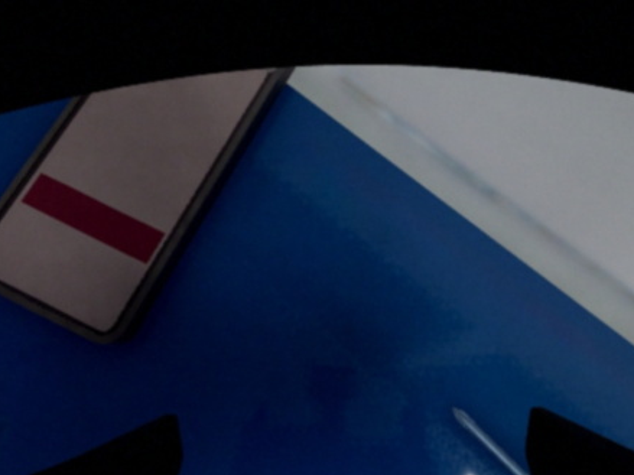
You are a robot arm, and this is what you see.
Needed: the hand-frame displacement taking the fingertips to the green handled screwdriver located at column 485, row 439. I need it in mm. Right 53 millimeters, down 52 millimeters, forward 61 millimeters
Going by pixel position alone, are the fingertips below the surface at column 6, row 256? Yes
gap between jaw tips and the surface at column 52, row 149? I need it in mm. 186 millimeters
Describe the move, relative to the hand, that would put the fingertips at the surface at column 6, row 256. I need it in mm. Left 145 millimeters, up 18 millimeters, forward 89 millimeters
